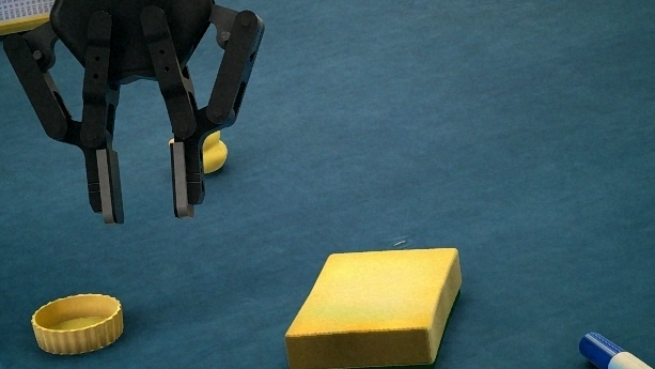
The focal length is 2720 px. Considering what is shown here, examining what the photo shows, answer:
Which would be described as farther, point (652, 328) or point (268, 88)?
point (268, 88)

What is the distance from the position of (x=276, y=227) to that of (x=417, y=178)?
0.094 metres

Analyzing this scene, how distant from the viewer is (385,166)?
5.171ft

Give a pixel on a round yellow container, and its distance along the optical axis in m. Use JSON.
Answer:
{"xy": [60, 325], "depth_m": 1.415}

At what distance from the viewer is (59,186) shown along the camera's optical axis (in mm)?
1619

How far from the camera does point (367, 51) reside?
70.09 inches

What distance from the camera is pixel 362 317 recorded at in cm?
131.1

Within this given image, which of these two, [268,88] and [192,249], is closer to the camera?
[192,249]

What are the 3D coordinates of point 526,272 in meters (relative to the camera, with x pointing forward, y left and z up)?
(1.403, -0.103, -0.045)

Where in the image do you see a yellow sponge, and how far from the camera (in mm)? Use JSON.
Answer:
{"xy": [388, 326], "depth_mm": 1296}

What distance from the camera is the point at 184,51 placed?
1.378 m

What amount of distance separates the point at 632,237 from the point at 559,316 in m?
0.099

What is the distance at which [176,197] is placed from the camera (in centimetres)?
137.1

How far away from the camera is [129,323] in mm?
1410

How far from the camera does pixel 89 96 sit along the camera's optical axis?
54.12 inches

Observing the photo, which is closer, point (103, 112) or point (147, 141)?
point (103, 112)

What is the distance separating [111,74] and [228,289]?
0.137 m

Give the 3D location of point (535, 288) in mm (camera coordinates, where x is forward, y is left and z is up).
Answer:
(1382, -106, -53)
